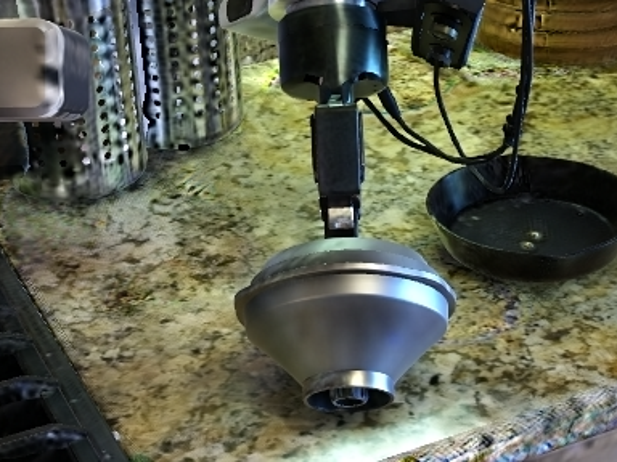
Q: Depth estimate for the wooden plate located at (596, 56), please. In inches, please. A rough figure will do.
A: I'd estimate 53 in.
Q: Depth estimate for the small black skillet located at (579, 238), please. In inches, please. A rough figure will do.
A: I'd estimate 41 in.
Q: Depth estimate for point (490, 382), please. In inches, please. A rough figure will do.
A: I'd estimate 35 in.
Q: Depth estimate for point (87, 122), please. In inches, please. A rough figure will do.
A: I'd estimate 44 in.
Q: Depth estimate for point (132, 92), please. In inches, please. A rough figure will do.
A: I'd estimate 45 in.
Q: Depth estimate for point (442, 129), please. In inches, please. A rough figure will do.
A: I'd estimate 49 in.
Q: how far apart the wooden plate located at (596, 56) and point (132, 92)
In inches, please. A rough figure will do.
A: 19 in or so.
